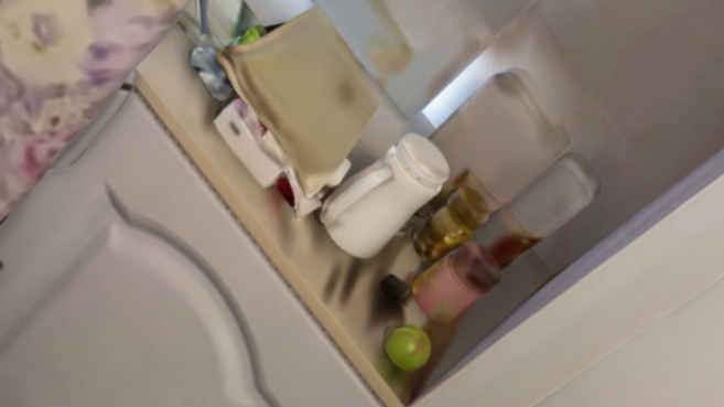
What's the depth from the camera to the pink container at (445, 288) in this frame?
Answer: approx. 117.7 cm
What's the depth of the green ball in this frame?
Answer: approx. 109.8 cm
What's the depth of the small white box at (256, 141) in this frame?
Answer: approx. 111.8 cm
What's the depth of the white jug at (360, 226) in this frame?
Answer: approx. 114.2 cm
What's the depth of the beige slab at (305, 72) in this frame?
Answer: approx. 117.9 cm
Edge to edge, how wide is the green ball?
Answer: approx. 4.6 cm
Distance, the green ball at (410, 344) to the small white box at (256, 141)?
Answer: approx. 24.9 cm
